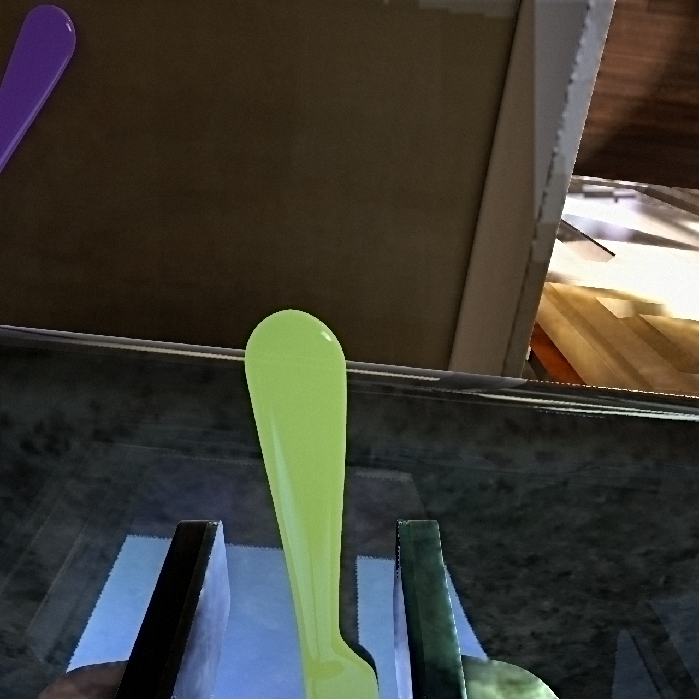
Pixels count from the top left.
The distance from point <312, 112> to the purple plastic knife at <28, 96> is 124 millimetres.
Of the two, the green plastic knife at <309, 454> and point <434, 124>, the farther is point <434, 124>.
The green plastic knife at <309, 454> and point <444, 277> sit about 198 millimetres from each other.
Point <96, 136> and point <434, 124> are 154 millimetres apart.
